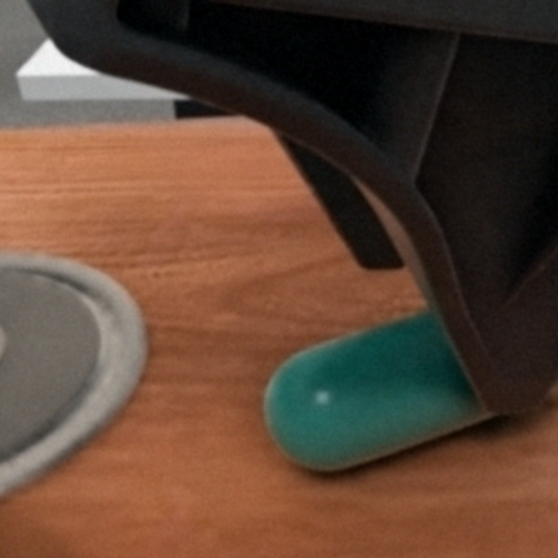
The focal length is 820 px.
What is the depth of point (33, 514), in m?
0.16
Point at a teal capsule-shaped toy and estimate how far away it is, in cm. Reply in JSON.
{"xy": [399, 384], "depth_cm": 15.5}
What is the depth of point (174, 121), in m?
0.31
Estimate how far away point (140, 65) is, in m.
0.07
